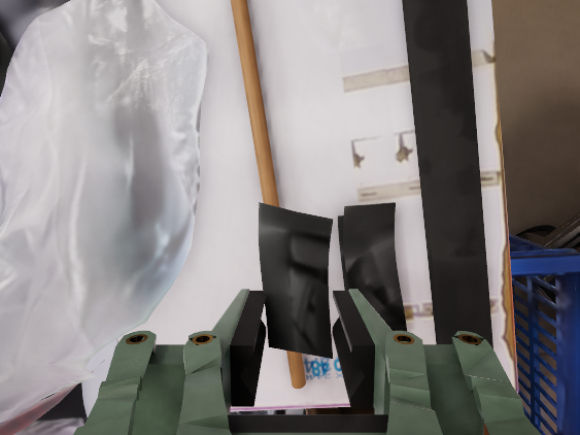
Looking at this photo, what's the depth of the spot at 87,81?
[A] 40.7 cm
[B] 164.9 cm
[C] 81.9 cm
[D] 20.2 cm
Answer: [D] 20.2 cm
Need the closer of the blue plastic crate located at 578,432 and the black strip located at 442,119 to the camera.
[A] the black strip
[B] the blue plastic crate
Answer: [A] the black strip
what depth is the brown wooden stick located at 259,106 at
[A] 39.1 cm
[B] 74.4 cm
[C] 141.4 cm
[D] 20.6 cm
Answer: [D] 20.6 cm
How far does the spot at 131,213 lie from the point of view of this shot?
[A] 20.7 cm
[B] 5.0 cm
[C] 10.1 cm
[D] 2.4 cm
Answer: [A] 20.7 cm
I want to know how far the spot at 408,421 is from the camera.
[A] 4.4 cm
[B] 6.4 cm
Answer: [B] 6.4 cm
Is the spot at 77,417 more remote from the camera than the spot at 143,260?
[A] Yes
[B] No
Answer: [A] Yes
